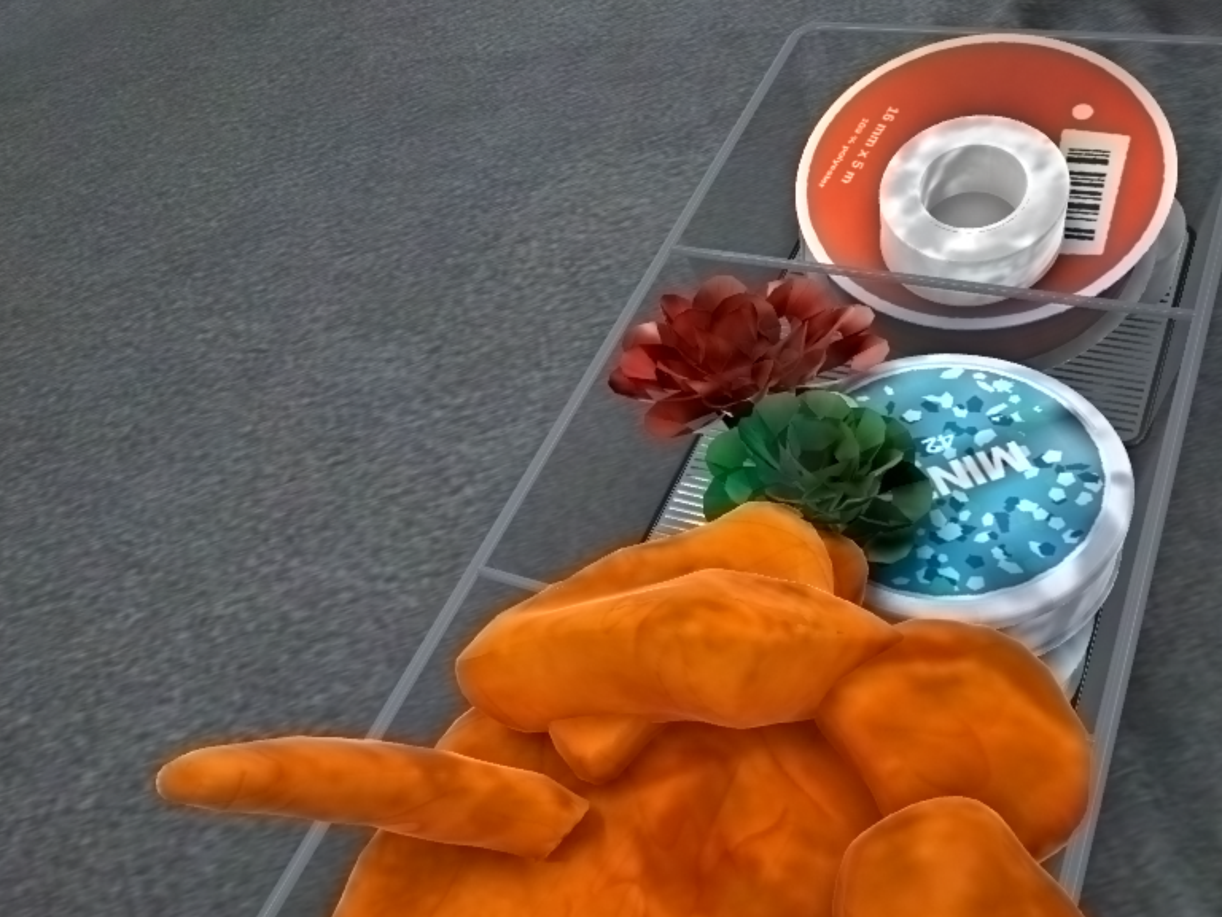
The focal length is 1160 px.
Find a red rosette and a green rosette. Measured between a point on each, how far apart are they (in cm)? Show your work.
Red rosette: at (723, 344), depth ~ 27.3 cm
Green rosette: at (825, 429), depth ~ 24.6 cm
Offset across the image ~ 2.9 cm
Depth offset = 27.3 - 24.6 = 2.7 cm
Total distance = sqrt(offset across the image**2 + depth offset**2) = sqrt(2.9**2 + 2.7**2) = 4.0 cm
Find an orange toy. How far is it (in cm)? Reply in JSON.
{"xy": [825, 850], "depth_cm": 20.4}
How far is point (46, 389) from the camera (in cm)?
42.7
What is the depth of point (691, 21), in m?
0.49
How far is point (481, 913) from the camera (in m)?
0.21
